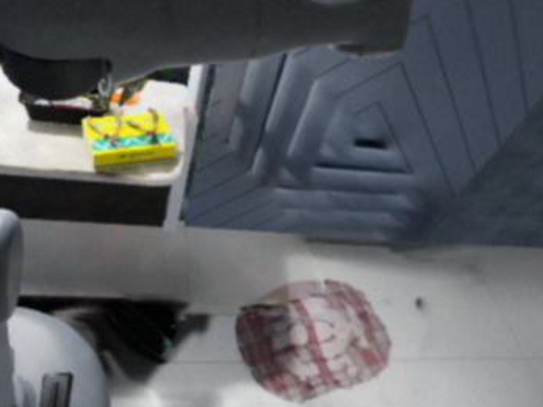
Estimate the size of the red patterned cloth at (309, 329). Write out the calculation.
Physical span ≈ 38.6 cm
Edge pixels: (291, 282), (333, 393)
Span in pixels = √((333 − 291)² + (393 − 282)²) = 119 px
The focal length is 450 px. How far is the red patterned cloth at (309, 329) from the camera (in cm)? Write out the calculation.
Depth = focal length × physical span / span in pixels = 450 × 38.6 / 119 = 146.0 cm
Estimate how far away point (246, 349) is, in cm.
140.7
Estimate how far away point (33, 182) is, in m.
1.418
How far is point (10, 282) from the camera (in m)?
0.641
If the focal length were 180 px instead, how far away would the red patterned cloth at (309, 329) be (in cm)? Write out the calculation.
Depth = focal length × physical span / span in pixels = 180 × 38.6 / 119 = 58.4 cm
